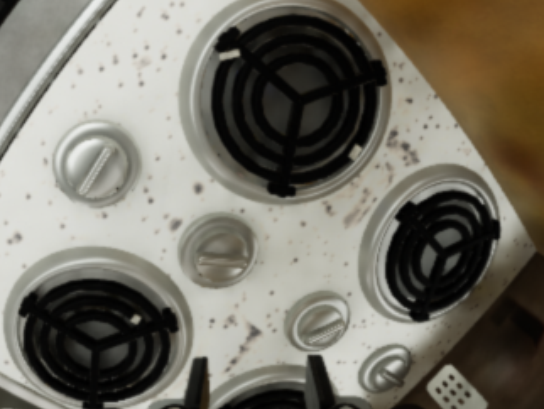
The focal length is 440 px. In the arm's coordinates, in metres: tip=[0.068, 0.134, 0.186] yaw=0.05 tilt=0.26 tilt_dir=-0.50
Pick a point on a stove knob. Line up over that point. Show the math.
Stove knob: pixel (228, 239)
Where the gripper would land: (216, 265)
Error right in the picture ≈ 0.009 m
Error up in the picture ≈ 0.017 m
Picture right, in the arm's axes = (cos(yaw), sin(yaw)) = (cos(0.05), sin(0.05)) = (0.999, 0.050)
Picture up, in the arm's axes = (-sin(yaw), cos(yaw)) = (-0.050, 0.999)
Move = error right × picture right + error up × picture up = 0.009 × (0.999, 0.050) + 0.017 × (-0.050, 0.999) = (0.008, 0.017) m
Target = tip + move = (0.068, 0.134) + (0.008, 0.017) = (0.076, 0.151) m
Length of the move = √(0.008² + 0.017²) = 0.019 m
Lined up before the move (within 0.02 m)? 0.019 < 0.02, so yes
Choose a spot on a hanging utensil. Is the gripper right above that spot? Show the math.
Hanging utensil: pixel (478, 406)
Where the gripper would land: (216, 265)
Error right in the picture ≈ 0.169 m
Error up in the picture ≈ -0.090 m
Picture right, in the arm's axes = (cos(yaw), sin(yaw)) = (cos(0.05), sin(0.05)) = (0.999, 0.050)
Picture up, in the arm's axes = (-sin(yaw), cos(yaw)) = (-0.050, 0.999)
Move = error right × picture right + error up × picture up = 0.169 × (0.999, 0.050) + (-0.090) × (-0.050, 0.999) = (0.173, -0.081) m
Target = tip + move = (0.068, 0.134) + (0.173, -0.081) = (0.241, 0.053) m
Length of the move = √(0.173² + (-0.081)²) = 0.191 m
Lined up (within 0.02 m)? 0.191 ≥ 0.02, so no
